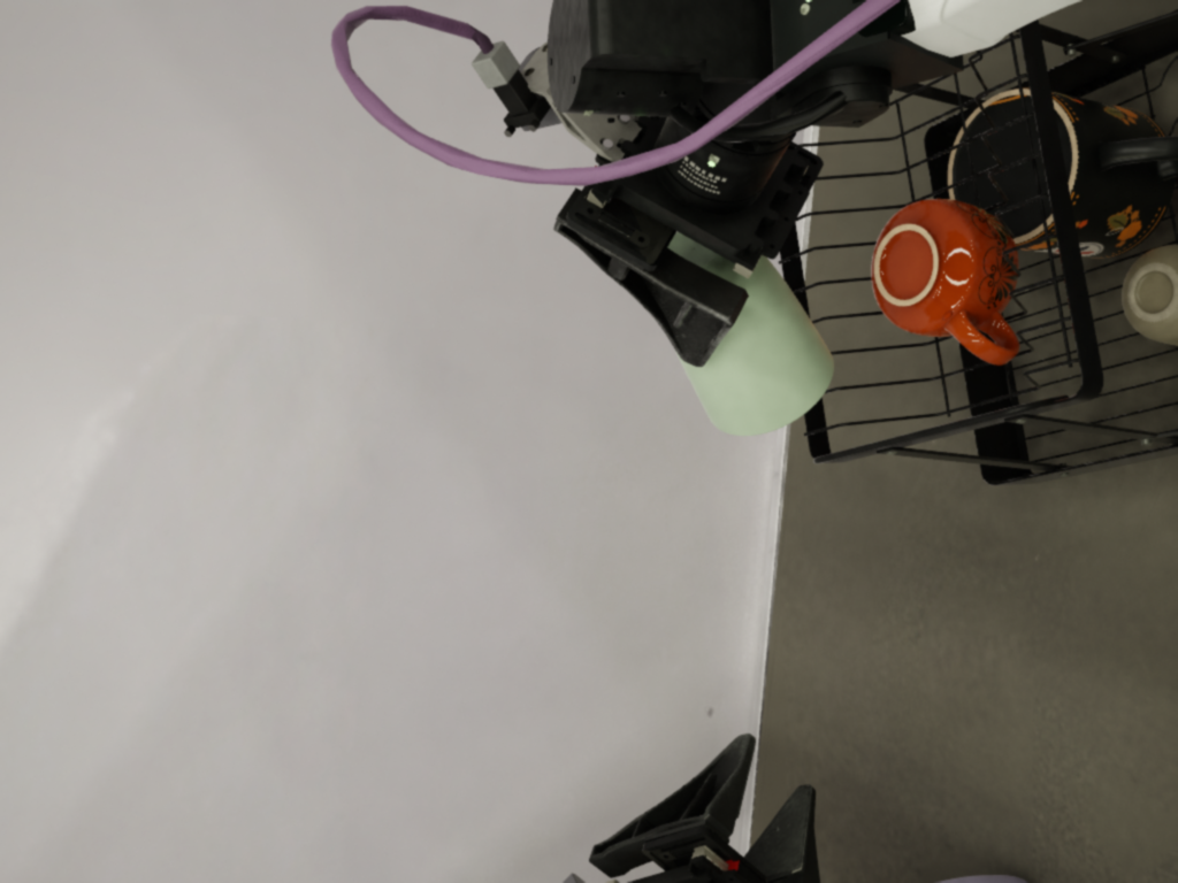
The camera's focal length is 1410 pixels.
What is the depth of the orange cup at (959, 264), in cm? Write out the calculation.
Real span ≈ 8.0 cm
Edge pixels: (932, 336), (981, 209)
Span in pixels = √((981 - 932)² + (336 - 209)²) = 136 px
Distance = focal length · real span / span in pixels = 1410 · 8.0 / 136 = 82.9 cm
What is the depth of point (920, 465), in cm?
115.4
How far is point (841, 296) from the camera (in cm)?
122.1
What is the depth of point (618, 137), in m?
0.69
